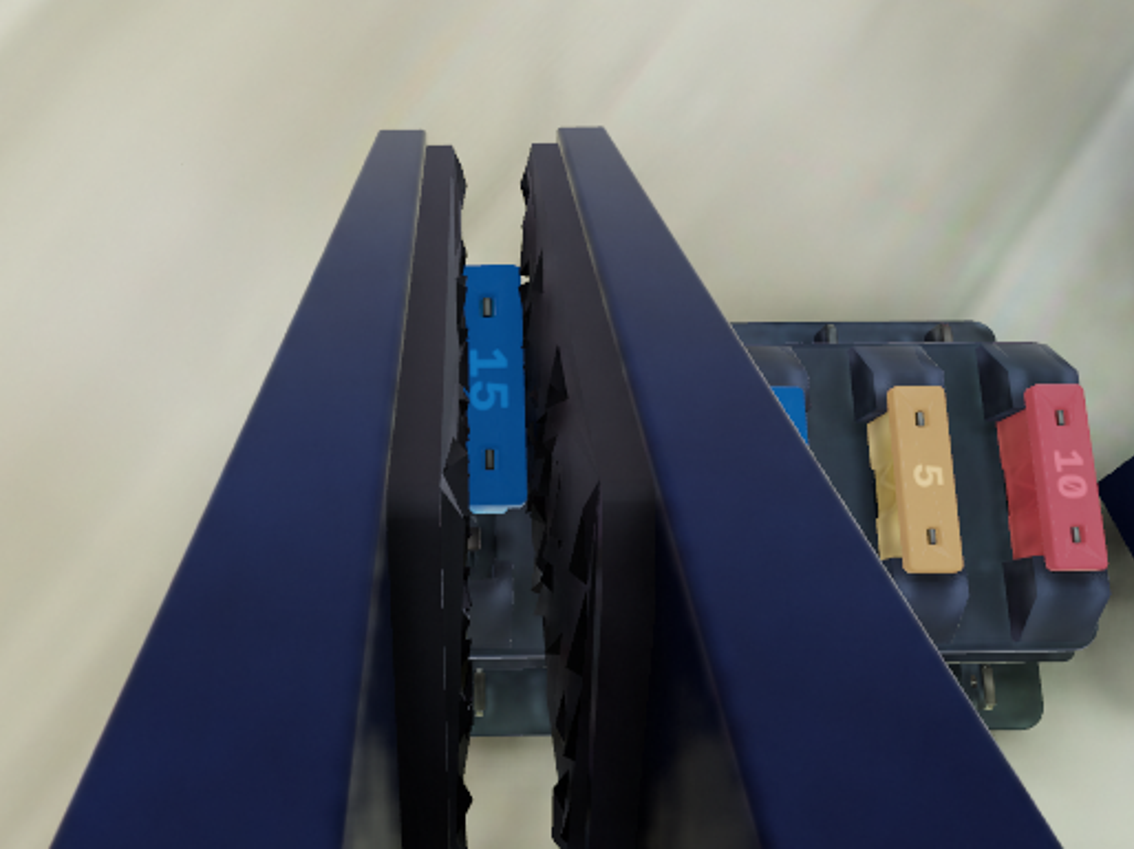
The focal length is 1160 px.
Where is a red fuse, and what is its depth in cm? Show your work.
Location: (1066, 534)
Endpoints: (1038, 383), (1062, 570)
Size in the image = √((1062 - 1038)² + (570 - 383)²) = 189 px
True size ≈ 1.9 cm
Depth = focal length · true size / size in the image = 1160 · 1.9 / 189 = 11.7 cm
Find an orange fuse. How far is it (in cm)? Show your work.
Location: (916, 417)
Endpoints: (904, 386), (922, 573)
Size in the image = √((922 - 904)² + (573 - 386)²) = 188 px
True size ≈ 1.9 cm
Depth = focal length · true size / size in the image = 1160 · 1.9 / 188 = 11.7 cm
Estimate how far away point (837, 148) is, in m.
0.167
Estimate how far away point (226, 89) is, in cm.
16.9
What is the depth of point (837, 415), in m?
0.129
